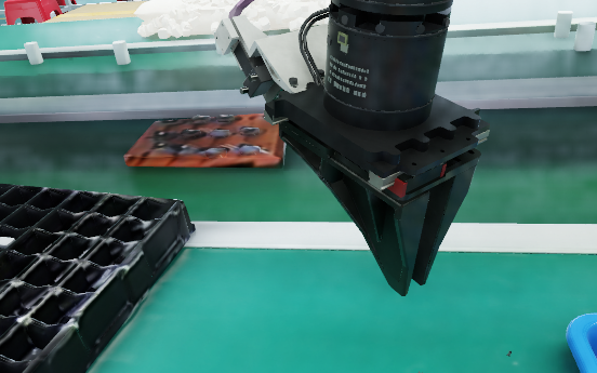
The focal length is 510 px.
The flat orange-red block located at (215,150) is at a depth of 636 millimeters.
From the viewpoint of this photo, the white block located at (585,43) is 890 millimeters away.
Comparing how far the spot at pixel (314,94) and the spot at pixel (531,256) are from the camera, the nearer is the spot at pixel (314,94).
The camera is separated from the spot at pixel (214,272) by 440 millimeters.
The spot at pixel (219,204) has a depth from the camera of 563 millimeters.
